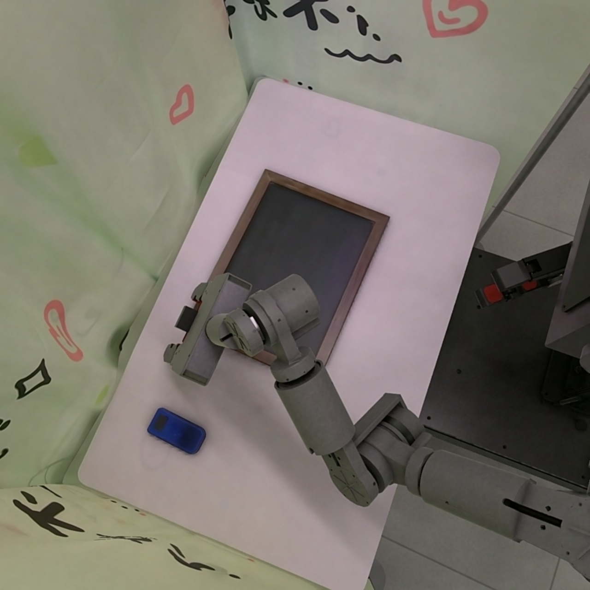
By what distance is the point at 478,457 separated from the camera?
1.779m

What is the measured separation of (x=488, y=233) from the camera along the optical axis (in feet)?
6.546

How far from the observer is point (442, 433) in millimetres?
1442

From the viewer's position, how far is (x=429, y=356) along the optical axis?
1.138 m

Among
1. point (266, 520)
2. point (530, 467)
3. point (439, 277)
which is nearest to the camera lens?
point (266, 520)

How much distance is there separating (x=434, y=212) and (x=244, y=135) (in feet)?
1.556

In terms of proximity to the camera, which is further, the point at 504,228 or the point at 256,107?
the point at 504,228

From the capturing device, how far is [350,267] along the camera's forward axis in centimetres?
118.9

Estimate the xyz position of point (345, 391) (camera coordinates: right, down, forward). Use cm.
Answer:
(10.1, 19.5, 112.5)

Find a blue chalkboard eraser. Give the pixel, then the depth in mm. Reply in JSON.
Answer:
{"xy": [187, 442], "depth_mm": 1089}

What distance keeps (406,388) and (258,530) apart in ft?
1.304

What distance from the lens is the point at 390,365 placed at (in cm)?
113.6

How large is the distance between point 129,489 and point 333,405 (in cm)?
57.4

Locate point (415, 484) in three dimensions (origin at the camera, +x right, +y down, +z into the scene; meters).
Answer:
(0.159, 0.248, 0.727)

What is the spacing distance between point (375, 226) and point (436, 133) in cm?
28.1

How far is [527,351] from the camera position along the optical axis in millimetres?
1463

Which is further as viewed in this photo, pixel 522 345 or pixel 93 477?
pixel 522 345

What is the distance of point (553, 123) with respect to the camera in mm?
2111
